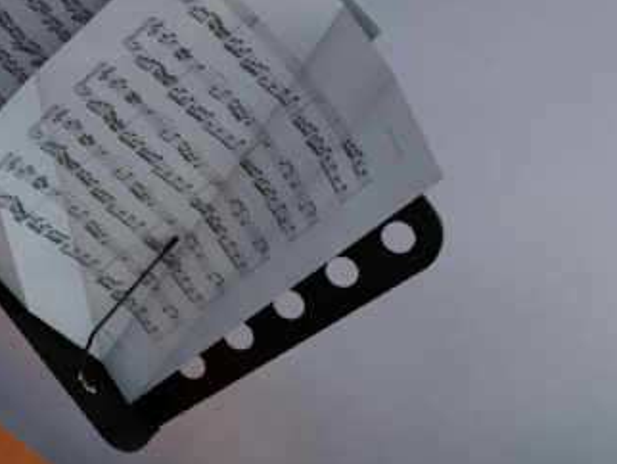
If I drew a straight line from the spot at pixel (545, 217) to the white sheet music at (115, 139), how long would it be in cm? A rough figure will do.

55

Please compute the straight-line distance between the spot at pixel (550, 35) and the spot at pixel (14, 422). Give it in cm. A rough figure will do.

75

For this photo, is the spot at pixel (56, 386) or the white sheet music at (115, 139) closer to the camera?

white sheet music at (115, 139)

